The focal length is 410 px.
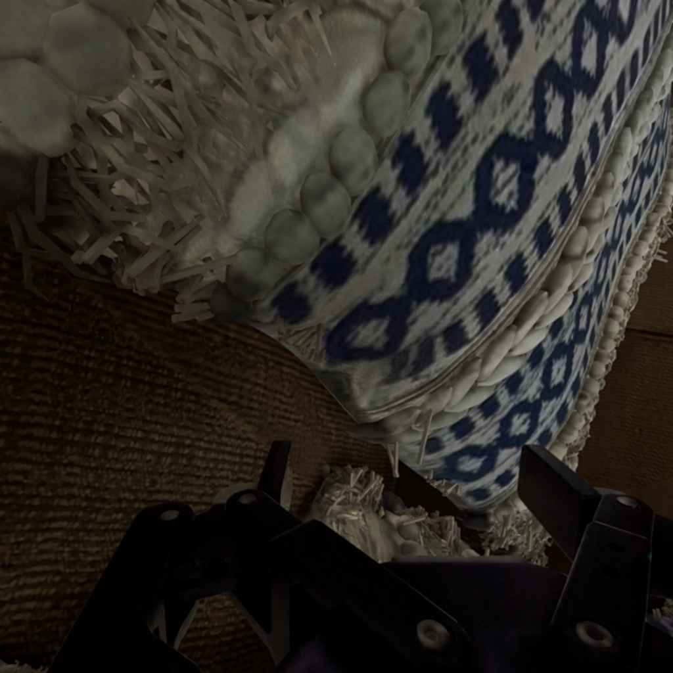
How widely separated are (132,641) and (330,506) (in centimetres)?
16.1

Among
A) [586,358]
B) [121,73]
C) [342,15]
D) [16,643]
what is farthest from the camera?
[586,358]

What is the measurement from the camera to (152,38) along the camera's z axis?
0.250 ft

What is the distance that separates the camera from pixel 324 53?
10.1cm

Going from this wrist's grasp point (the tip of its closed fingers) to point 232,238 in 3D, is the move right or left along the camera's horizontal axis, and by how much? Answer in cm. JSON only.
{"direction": "left", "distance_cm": 5.3}

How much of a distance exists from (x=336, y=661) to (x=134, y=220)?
3.63 inches

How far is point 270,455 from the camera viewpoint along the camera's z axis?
13.6 centimetres

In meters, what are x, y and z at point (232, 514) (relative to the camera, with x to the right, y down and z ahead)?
(-0.025, 0.044, 0.100)

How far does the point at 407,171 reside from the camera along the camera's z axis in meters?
0.134

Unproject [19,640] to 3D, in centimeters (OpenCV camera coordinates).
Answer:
(-10.1, 9.7, 12.9)

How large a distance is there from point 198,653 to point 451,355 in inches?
6.71

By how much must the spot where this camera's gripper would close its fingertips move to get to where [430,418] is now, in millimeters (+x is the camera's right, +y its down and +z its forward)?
(21, -6, 34)

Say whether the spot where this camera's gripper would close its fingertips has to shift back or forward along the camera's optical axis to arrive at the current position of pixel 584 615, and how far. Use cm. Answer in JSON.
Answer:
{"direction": "back", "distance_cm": 9.8}

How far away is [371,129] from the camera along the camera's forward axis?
11.4cm

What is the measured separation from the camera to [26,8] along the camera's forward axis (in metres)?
0.072

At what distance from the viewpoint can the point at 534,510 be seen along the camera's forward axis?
0.141 m

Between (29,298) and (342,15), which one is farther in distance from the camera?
(29,298)

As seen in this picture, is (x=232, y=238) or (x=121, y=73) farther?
(x=232, y=238)

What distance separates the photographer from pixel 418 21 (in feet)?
0.349

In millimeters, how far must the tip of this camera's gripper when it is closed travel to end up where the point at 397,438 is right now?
52

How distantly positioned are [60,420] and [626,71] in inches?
12.14

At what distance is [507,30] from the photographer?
0.143m

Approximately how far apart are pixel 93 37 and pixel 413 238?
10.8 cm

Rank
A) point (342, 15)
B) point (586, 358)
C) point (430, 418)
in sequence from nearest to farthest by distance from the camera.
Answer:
1. point (342, 15)
2. point (430, 418)
3. point (586, 358)

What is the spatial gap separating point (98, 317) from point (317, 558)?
116 mm

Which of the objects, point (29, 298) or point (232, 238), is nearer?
point (232, 238)

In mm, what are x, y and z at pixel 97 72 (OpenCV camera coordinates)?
(-43, -47, 73)
